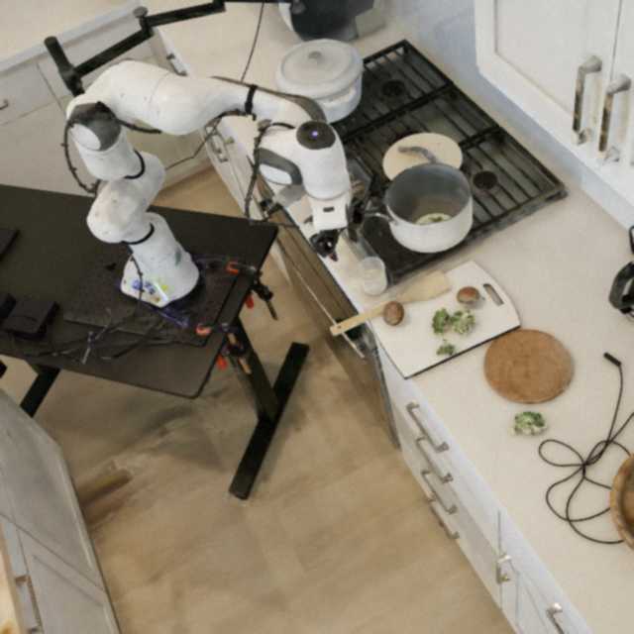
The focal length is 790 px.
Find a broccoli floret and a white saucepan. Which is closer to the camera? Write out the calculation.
Broccoli floret: pixel (526, 416), depth ≈ 157.5 cm
White saucepan: pixel (415, 207), depth ≈ 194.5 cm
Depths: 157.5 < 194.5
Answer: broccoli floret
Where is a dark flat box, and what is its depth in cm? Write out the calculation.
Pixel: (44, 314)
Opposite edges: (19, 336), (42, 298)
Size in the image = √((42 - 19)² + (336 - 298)²) = 44 px
Actual size ≈ 12.5 cm
Distance = focal length × actual size / size in the image = 790 × 12.5 / 44 = 224.4 cm
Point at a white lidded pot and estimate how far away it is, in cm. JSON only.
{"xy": [349, 97], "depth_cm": 208.8}
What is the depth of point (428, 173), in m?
1.90
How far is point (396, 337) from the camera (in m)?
1.78
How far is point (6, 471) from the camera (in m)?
2.12
